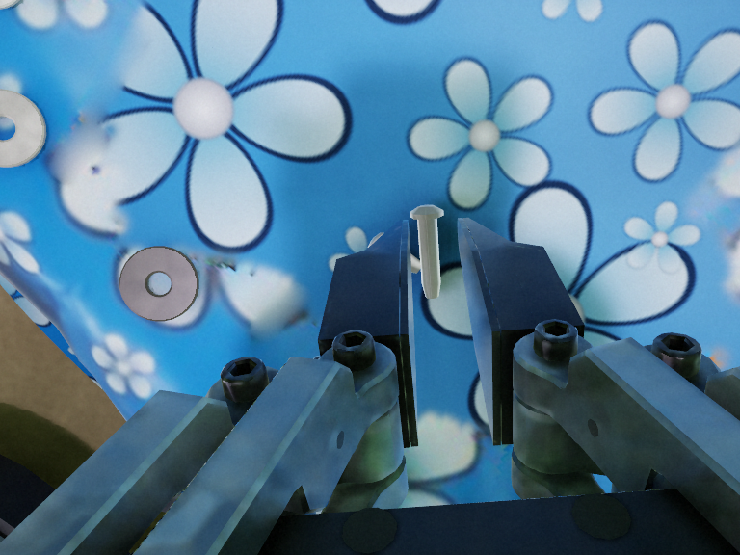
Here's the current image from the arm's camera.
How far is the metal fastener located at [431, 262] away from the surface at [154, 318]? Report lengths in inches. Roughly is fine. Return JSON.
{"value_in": 3}
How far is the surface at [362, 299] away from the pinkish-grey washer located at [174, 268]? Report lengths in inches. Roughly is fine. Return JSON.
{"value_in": 3}
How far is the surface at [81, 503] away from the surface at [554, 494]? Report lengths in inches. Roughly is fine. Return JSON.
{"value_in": 2}
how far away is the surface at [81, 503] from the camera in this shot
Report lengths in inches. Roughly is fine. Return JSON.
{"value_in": 2}
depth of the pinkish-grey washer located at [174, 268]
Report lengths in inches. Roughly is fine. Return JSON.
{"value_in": 6}
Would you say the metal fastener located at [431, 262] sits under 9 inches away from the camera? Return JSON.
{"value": true}
